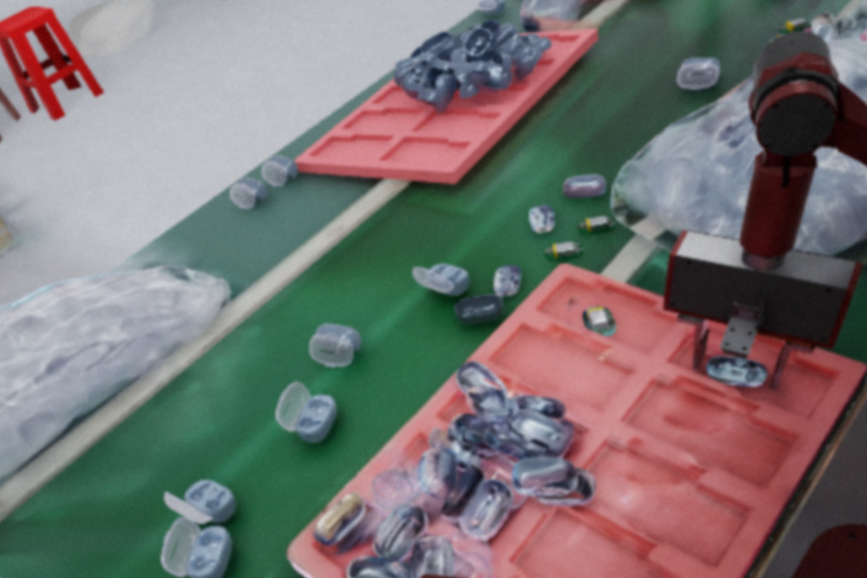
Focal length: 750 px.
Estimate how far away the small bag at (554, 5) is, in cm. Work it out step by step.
Physical size ≈ 15.7 cm
Edges: (522, 5), (598, 5)
Size in the image = 598 − 522 = 76 px
Depth = focal length × physical size ÷ size in the image = 750 × 15.7 ÷ 76 = 154.9 cm
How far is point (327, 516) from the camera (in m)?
0.754
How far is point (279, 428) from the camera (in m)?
0.946
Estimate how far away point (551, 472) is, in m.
0.727
